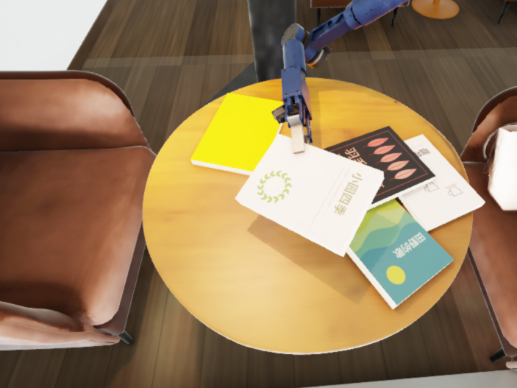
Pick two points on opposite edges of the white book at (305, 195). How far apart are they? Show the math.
Physical size ≈ 15.3 cm
Edge pixels: (288, 228), (328, 151)
Size in the image = √((328 − 288)² + (228 − 151)²) = 87 px
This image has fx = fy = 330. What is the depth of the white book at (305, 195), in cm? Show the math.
Depth = focal length × physical size ÷ size in the image = 330 × 15.3 ÷ 87 = 58.0 cm
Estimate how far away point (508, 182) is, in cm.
104.9
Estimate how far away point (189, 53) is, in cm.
226.6
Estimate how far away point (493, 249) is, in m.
1.004
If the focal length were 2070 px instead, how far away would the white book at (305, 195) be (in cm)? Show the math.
Depth = focal length × physical size ÷ size in the image = 2070 × 15.3 ÷ 87 = 364.0 cm
